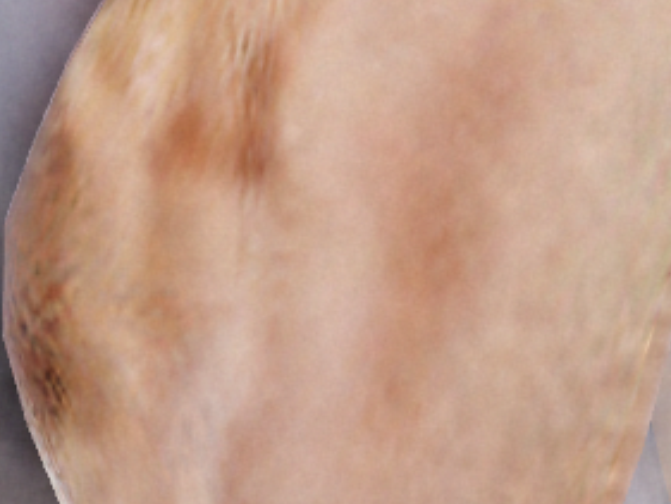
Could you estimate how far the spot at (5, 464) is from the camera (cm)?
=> About 17.0 centimetres
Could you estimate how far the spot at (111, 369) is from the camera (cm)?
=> About 13.9 centimetres
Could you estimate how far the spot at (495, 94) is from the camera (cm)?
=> About 11.9 centimetres
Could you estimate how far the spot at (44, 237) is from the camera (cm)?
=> About 14.4 centimetres
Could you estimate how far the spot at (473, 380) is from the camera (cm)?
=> About 11.9 centimetres
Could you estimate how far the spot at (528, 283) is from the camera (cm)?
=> About 11.9 centimetres
